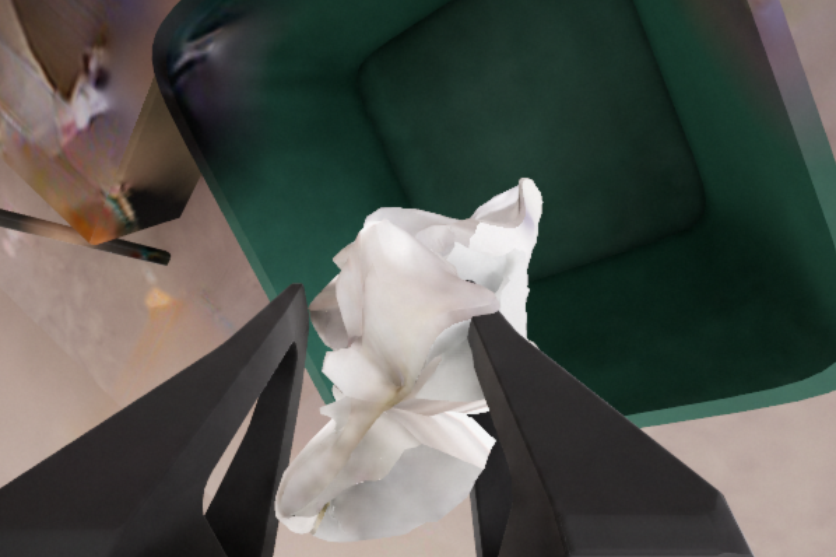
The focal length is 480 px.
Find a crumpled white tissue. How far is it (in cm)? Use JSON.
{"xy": [372, 461], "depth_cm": 10.0}
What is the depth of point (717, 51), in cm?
25.3
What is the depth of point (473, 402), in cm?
9.3
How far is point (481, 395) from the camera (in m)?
0.09
